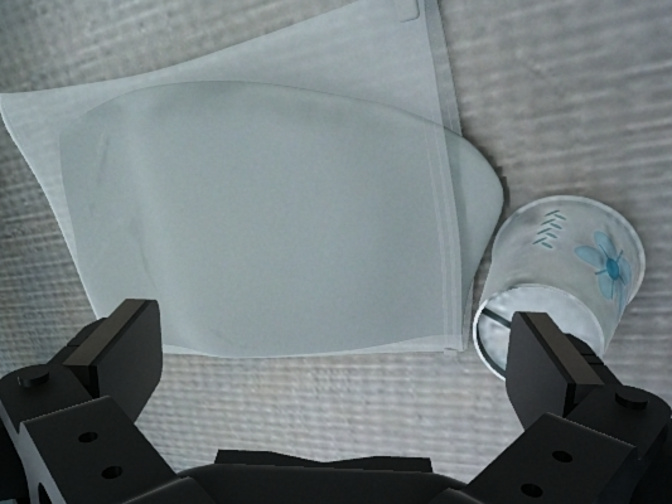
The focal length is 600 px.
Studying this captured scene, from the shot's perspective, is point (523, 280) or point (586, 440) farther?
point (523, 280)

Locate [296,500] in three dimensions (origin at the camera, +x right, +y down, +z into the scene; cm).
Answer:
(-0.5, 3.2, 7.7)

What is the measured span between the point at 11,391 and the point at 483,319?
0.635 ft

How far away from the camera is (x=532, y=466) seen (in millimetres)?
76

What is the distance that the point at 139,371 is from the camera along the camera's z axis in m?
0.133

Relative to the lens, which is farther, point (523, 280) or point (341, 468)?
point (523, 280)

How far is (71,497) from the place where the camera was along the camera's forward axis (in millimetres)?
68

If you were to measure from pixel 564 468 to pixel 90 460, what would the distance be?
0.059 m

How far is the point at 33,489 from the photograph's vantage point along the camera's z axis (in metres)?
0.084

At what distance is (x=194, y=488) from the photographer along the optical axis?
0.066 meters

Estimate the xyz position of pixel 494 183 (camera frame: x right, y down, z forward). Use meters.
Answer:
(0.075, -0.032, 0.287)

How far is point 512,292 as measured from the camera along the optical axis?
244 mm

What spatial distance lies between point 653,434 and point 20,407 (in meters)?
0.098

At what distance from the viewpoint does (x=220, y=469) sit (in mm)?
83

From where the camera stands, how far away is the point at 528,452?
78 millimetres

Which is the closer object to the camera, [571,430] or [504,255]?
[571,430]

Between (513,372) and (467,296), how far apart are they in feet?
0.581
